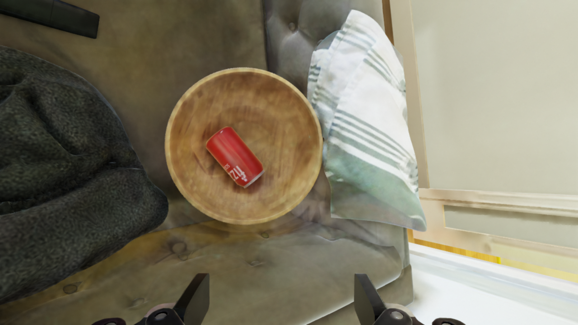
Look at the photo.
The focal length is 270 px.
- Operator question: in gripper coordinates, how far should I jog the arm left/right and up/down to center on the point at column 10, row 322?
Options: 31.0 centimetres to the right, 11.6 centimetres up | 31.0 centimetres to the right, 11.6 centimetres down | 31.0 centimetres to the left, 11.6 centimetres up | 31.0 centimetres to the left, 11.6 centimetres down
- 31.0 centimetres to the left, 11.6 centimetres down
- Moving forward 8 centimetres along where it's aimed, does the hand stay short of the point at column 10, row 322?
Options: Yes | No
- Yes
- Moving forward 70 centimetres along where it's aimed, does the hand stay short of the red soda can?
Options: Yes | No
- No
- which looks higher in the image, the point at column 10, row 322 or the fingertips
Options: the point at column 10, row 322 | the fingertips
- the fingertips
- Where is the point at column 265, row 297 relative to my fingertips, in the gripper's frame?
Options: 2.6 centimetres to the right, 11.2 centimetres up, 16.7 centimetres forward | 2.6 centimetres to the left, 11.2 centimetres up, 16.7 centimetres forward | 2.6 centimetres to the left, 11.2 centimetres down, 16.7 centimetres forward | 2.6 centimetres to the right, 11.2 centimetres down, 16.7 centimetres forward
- 2.6 centimetres to the left, 11.2 centimetres down, 16.7 centimetres forward
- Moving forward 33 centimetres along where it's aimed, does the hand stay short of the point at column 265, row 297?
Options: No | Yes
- No
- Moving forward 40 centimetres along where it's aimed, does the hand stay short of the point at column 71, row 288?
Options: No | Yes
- No
